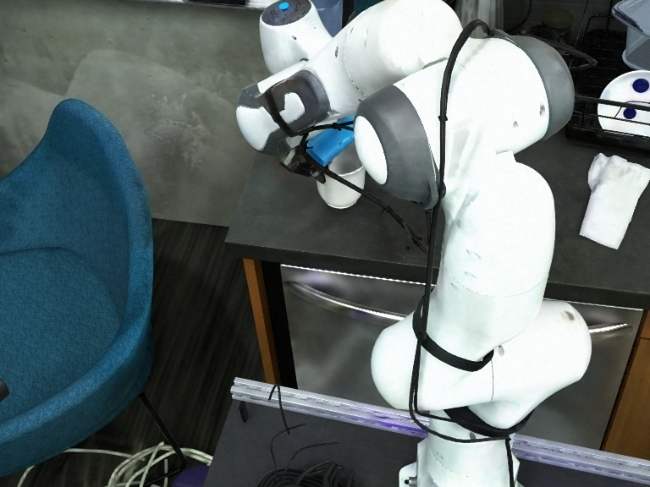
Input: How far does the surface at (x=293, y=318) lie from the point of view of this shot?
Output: The surface at (x=293, y=318) sits about 1.72 m away.
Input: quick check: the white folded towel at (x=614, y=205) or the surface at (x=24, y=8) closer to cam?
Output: The white folded towel at (x=614, y=205), by the look of it.
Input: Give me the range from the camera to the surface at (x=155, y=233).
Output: Somewhere near 2.80 m.
